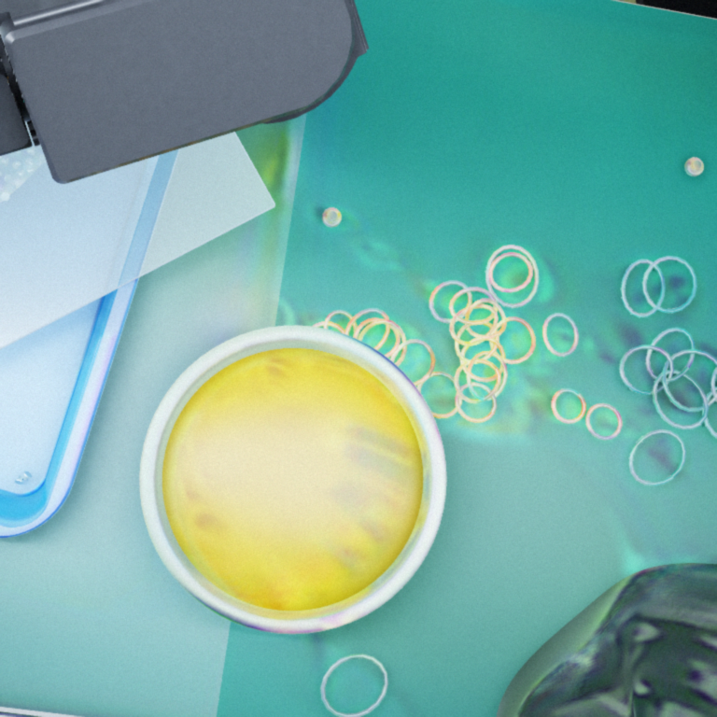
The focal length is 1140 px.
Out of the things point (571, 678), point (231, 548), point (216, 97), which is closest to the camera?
point (216, 97)

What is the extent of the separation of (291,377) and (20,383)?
192mm

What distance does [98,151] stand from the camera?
0.561m

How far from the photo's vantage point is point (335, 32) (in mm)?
570

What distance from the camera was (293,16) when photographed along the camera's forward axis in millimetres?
558

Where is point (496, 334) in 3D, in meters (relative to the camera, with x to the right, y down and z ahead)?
(0.098, -0.017, 0.816)

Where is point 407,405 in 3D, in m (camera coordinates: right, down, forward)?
(0.033, 0.031, 0.759)

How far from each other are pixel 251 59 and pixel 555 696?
468 mm

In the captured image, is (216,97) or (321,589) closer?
(216,97)

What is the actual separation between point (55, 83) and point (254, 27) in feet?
0.323

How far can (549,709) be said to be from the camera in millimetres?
765

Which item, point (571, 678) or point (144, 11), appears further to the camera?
point (571, 678)

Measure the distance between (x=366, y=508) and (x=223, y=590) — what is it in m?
0.106

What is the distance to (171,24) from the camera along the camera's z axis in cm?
53.9

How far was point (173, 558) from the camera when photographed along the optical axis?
2.380 ft

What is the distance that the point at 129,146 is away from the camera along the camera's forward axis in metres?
0.565

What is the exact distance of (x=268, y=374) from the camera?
750mm

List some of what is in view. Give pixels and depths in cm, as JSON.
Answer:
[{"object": "single pale band", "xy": [326, 702], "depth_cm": 78.2}]
